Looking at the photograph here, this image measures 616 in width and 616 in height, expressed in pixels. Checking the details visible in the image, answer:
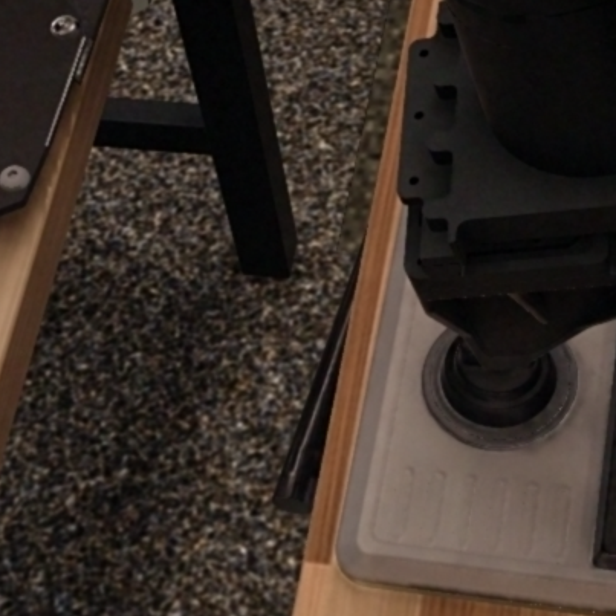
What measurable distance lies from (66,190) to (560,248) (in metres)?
0.260

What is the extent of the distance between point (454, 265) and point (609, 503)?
0.414 ft

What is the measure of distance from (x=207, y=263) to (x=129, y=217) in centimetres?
7.3

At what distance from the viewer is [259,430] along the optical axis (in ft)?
3.772

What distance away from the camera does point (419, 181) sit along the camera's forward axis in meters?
0.414

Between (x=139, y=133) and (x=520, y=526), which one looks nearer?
(x=520, y=526)

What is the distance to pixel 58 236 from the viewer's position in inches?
24.29

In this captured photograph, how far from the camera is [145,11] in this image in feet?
4.454

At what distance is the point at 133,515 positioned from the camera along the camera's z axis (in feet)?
3.695

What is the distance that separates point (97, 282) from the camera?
122.7 centimetres

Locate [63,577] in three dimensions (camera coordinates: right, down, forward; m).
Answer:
(-0.157, 0.173, 1.109)

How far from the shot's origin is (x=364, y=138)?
1.270 m

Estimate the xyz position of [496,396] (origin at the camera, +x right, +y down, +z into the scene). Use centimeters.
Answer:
(5.7, 2.7, 51.4)

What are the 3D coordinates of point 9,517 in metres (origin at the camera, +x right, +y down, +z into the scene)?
(-0.195, 0.138, 1.135)

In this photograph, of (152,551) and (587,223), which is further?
(152,551)

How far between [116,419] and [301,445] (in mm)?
587

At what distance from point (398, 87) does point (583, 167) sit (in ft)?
0.751

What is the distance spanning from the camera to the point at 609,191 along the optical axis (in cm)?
38.9

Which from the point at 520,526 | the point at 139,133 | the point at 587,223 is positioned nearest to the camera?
the point at 587,223

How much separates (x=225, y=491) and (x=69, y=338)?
167 mm

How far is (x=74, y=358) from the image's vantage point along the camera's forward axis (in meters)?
1.195

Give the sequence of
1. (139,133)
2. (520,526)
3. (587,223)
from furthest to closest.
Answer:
(139,133) > (520,526) > (587,223)

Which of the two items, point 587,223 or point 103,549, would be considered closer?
point 587,223
